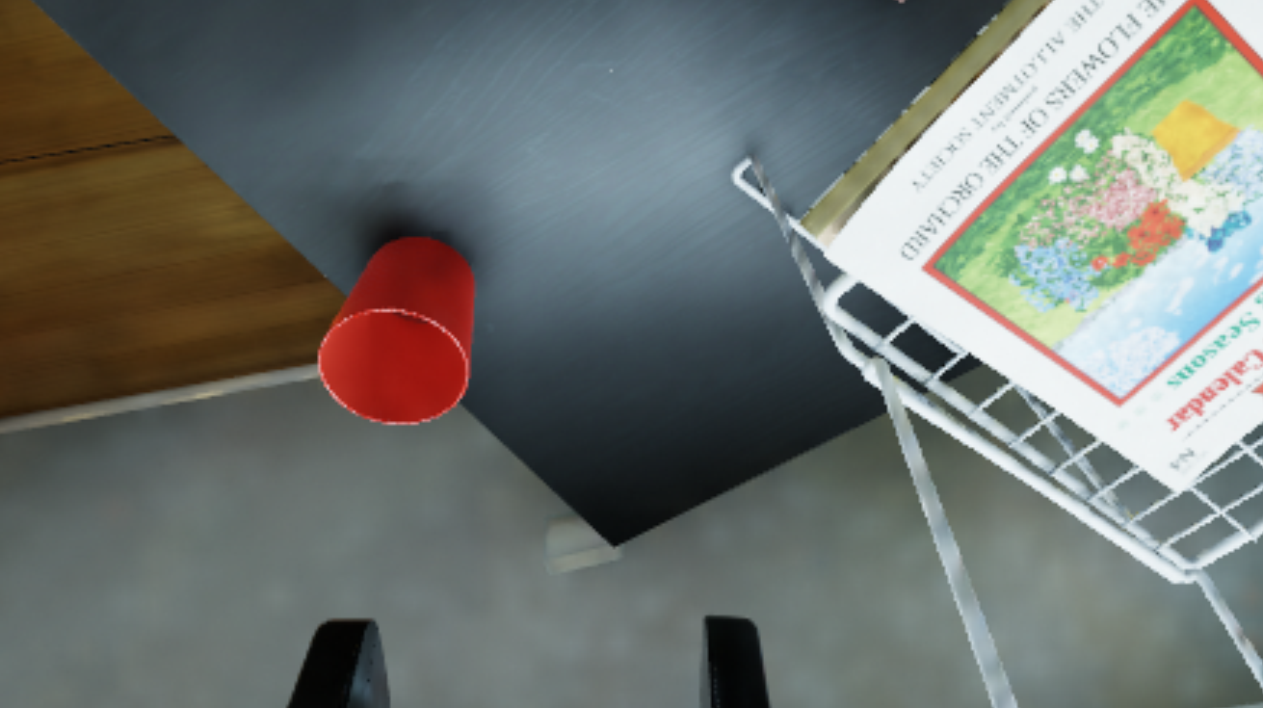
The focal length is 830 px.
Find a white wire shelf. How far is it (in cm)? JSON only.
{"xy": [885, 382], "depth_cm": 27.8}
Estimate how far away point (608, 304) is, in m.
0.514
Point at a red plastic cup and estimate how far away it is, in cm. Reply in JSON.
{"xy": [420, 293], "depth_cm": 42.4}
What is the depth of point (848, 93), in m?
0.450
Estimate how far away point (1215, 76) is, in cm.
23.8
